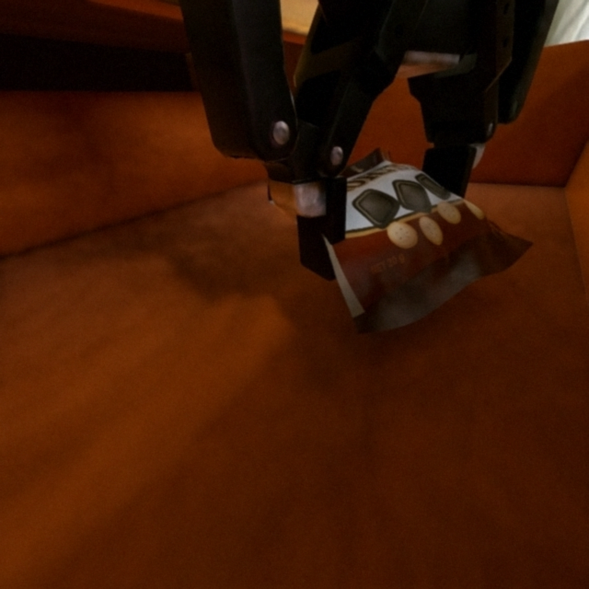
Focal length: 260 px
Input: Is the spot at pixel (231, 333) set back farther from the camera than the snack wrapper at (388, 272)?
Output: Yes.
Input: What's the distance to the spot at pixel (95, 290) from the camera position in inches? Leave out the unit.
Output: 6.7
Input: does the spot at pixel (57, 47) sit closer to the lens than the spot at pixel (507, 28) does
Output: No.
